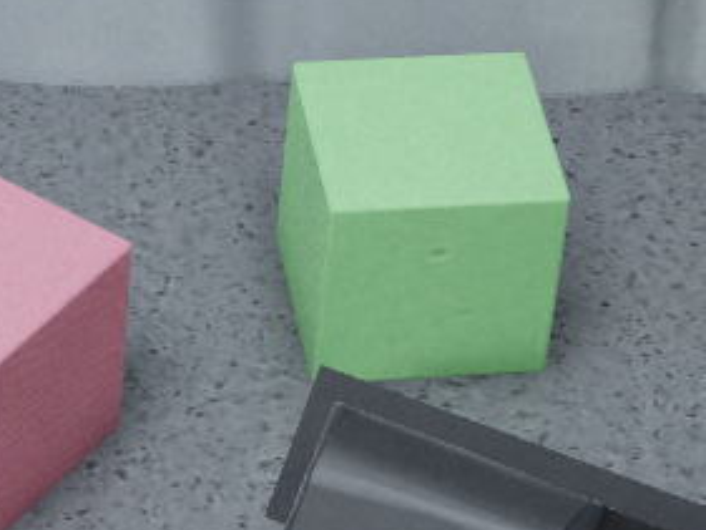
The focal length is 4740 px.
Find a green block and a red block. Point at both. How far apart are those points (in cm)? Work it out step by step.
Green block: pixel (375, 164), depth ≈ 105.7 cm
Red block: pixel (23, 330), depth ≈ 100.9 cm
Gap in the image plane ≈ 8.8 cm
Depth gap = 105.7 − 100.9 = 4.8 cm
Total distance = √(gap in the image plane² + depth gap²) = √(8.8² + 4.8²) = 10.0 cm
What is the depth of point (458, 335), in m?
1.07
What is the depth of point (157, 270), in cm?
110.8
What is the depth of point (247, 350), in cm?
108.7
